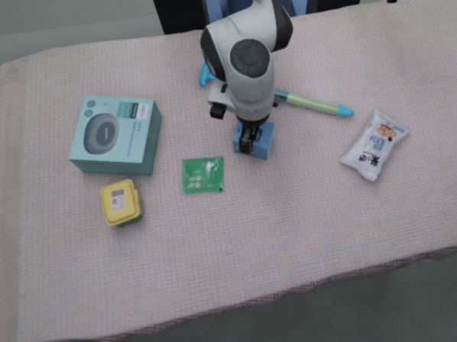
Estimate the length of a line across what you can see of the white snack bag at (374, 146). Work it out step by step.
Real size: about 9.0 cm
Edges: (359, 135), (388, 155)
Apparent size = sqrt((388 - 359)^2 + (155 - 135)^2) = 35 px
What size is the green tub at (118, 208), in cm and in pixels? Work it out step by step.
Real size: about 10.1 cm
Edges: (114, 182), (127, 225)
Apparent size = sqrt((127 - 114)^2 + (225 - 182)^2) = 45 px
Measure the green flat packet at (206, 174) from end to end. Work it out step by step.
Real size: about 10.1 cm
Edges: (181, 176), (223, 174)
Apparent size = sqrt((223 - 181)^2 + (176 - 174)^2) = 42 px
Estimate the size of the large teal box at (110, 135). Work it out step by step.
Real size: about 18.7 cm
Edges: (75, 133), (158, 138)
Apparent size = sqrt((158 - 75)^2 + (138 - 133)^2) = 83 px
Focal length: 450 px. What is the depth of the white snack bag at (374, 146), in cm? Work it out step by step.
Distance from the camera = focal length * real size / apparent size = 450 * 9.0 / 35 = 115.7 cm
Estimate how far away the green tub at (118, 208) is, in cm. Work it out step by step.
Distance from the camera = focal length * real size / apparent size = 450 * 10.1 / 45 = 101.0 cm
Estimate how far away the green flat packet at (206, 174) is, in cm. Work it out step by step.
Distance from the camera = focal length * real size / apparent size = 450 * 10.1 / 42 = 108.2 cm
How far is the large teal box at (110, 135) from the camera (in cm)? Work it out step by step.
Distance from the camera = focal length * real size / apparent size = 450 * 18.7 / 83 = 101.4 cm
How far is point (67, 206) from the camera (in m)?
1.05
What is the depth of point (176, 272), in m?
1.00
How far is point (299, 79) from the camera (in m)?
1.23
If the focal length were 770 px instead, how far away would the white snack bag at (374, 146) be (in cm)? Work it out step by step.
Distance from the camera = focal length * real size / apparent size = 770 * 9.0 / 35 = 198.0 cm
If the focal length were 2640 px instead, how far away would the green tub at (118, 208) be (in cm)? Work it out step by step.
Distance from the camera = focal length * real size / apparent size = 2640 * 10.1 / 45 = 592.5 cm
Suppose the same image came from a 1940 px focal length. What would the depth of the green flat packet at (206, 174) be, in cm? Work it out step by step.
Distance from the camera = focal length * real size / apparent size = 1940 * 10.1 / 42 = 466.5 cm
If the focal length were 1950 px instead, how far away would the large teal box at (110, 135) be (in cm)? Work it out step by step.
Distance from the camera = focal length * real size / apparent size = 1950 * 18.7 / 83 = 439.3 cm
